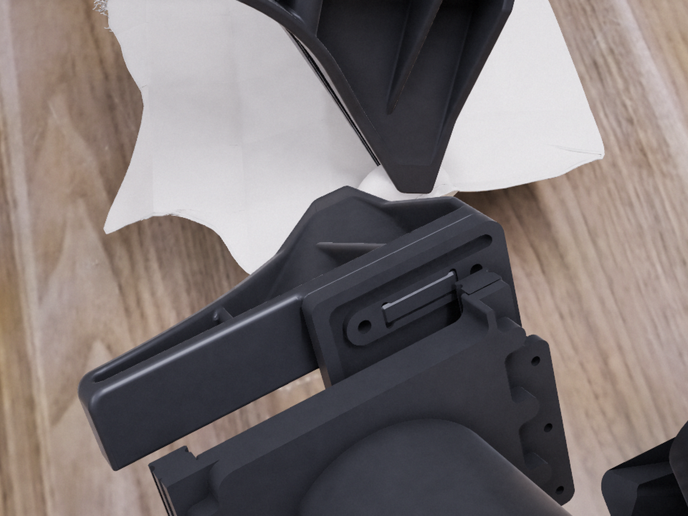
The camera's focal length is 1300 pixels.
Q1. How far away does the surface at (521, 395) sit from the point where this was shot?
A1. ~296 mm

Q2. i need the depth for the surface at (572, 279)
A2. ~518 mm

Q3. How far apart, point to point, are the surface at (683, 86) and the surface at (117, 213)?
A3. ~254 mm

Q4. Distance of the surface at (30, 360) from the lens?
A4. ~514 mm

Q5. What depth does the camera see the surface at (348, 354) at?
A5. ~290 mm

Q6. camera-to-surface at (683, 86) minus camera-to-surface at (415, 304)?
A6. ~275 mm

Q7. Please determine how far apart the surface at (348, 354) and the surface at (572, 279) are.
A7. ~245 mm

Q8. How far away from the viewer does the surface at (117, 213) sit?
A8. ~484 mm

